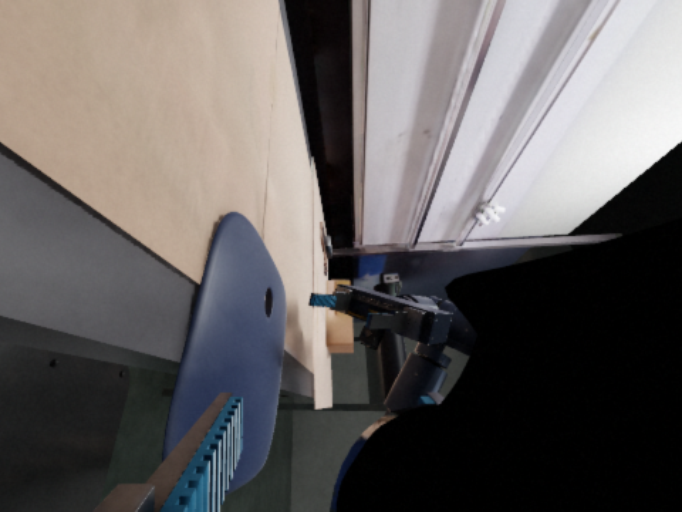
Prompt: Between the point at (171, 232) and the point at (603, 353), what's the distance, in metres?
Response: 0.174m

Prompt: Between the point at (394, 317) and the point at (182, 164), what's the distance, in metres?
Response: 0.297m

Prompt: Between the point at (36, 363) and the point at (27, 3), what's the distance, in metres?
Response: 0.463m

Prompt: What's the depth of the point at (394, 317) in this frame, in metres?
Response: 0.388m

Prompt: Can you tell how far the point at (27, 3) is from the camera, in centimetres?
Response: 8.3cm

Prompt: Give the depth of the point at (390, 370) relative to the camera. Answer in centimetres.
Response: 117.1cm

